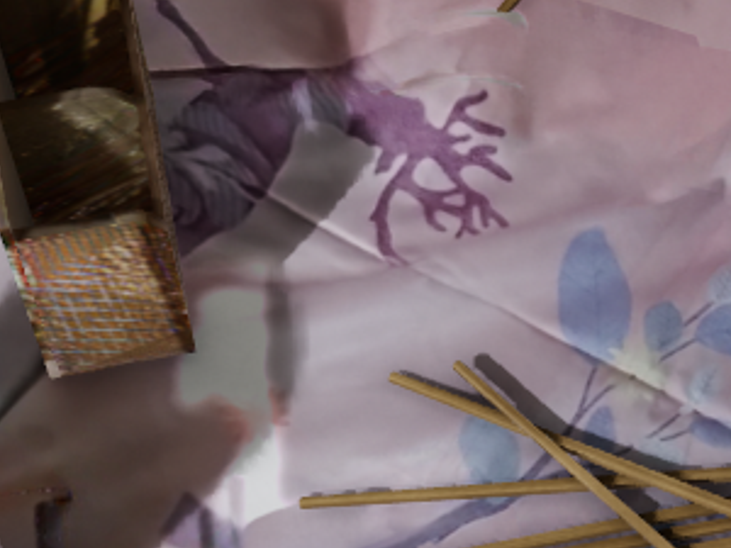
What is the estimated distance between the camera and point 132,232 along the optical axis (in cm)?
115.5

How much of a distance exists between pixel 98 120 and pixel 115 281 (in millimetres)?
72

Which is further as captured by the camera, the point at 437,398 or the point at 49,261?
the point at 437,398

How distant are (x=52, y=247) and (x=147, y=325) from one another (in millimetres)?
95

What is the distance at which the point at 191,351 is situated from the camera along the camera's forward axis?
126.9cm

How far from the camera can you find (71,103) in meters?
1.181

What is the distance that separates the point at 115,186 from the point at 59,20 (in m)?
0.081

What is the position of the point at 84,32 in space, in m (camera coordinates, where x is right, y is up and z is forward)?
(-0.131, 0.113, 1.253)

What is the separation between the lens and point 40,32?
124.6cm

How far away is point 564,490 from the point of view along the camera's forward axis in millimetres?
1227

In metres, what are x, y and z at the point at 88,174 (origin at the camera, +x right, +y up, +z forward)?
(-0.128, 0.046, 1.238)

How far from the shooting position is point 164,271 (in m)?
1.192

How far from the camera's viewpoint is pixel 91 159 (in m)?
1.226

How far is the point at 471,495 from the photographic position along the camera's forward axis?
1227mm

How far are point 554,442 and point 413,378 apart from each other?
74 mm
